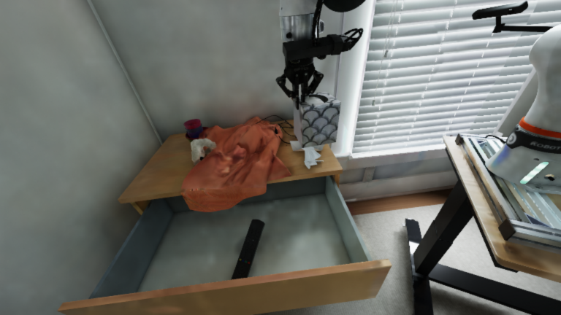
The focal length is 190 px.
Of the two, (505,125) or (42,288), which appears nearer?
(42,288)

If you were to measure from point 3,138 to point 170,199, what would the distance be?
0.48 m

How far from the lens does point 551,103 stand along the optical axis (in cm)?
45.6

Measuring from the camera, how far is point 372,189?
147.5cm

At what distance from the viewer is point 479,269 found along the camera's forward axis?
102.8cm

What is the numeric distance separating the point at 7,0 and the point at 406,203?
6.862ft

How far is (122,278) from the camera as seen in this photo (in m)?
0.58

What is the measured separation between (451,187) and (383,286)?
1094 millimetres

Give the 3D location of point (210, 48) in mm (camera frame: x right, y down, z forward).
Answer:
(-319, -499, 857)

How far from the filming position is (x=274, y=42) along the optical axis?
866 mm

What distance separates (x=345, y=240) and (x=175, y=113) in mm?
1015

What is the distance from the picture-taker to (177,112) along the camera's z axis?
100.6 centimetres

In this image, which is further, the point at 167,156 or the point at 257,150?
the point at 167,156

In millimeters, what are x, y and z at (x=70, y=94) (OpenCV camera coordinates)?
(-696, -209, 622)

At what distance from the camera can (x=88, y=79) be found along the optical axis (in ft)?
2.25

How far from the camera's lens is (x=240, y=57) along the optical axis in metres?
0.89

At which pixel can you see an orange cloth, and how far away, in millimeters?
[239, 179], 659 millimeters

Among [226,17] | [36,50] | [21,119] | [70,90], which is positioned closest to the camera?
[21,119]
